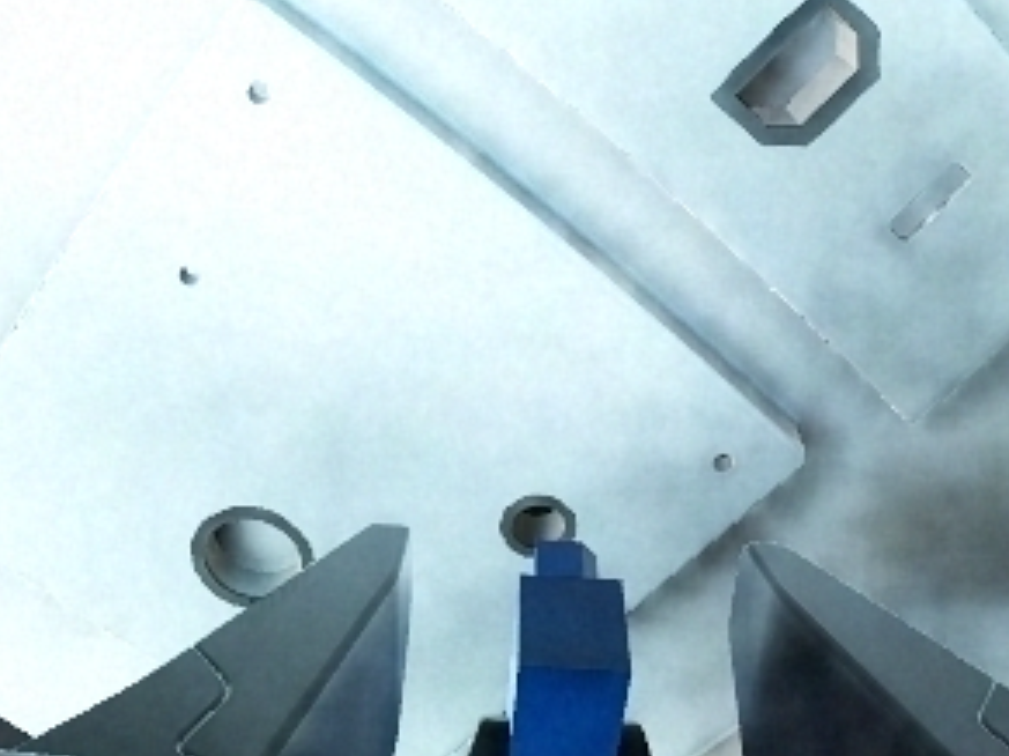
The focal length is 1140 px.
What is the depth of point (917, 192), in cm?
14.8
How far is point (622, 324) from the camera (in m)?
0.164
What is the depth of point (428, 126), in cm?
14.9
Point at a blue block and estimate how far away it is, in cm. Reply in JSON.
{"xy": [546, 705], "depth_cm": 12.2}
